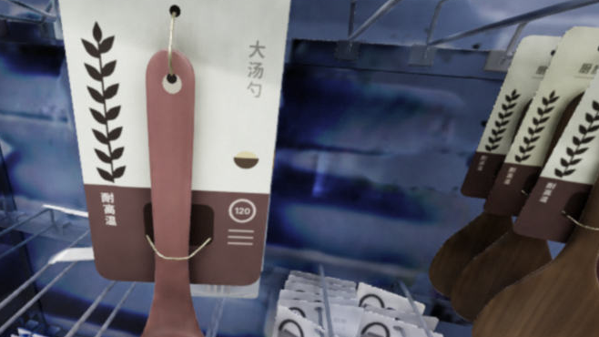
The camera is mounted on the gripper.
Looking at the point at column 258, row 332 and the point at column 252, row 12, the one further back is the point at column 258, row 332.
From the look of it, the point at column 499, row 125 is 28.4 cm from the camera.
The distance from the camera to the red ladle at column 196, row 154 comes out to 9.7 cm.
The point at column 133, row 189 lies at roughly 9.6 cm from the camera.
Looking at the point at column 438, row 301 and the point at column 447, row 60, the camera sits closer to the point at column 447, row 60.
